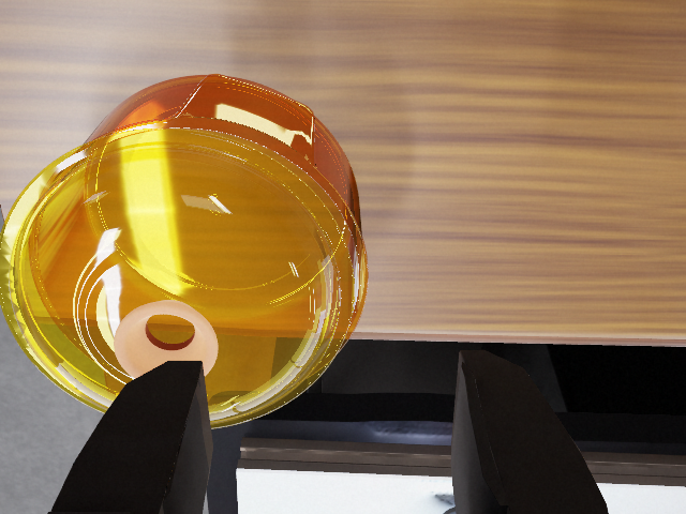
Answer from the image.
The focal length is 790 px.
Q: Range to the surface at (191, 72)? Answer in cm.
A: 20.9cm
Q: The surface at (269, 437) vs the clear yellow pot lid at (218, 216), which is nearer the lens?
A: the clear yellow pot lid at (218, 216)
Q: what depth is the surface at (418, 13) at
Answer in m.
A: 0.200m
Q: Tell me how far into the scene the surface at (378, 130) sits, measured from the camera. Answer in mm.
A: 217mm
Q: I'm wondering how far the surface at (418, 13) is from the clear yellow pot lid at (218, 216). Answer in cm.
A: 7.5cm
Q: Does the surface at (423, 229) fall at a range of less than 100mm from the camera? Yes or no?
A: no
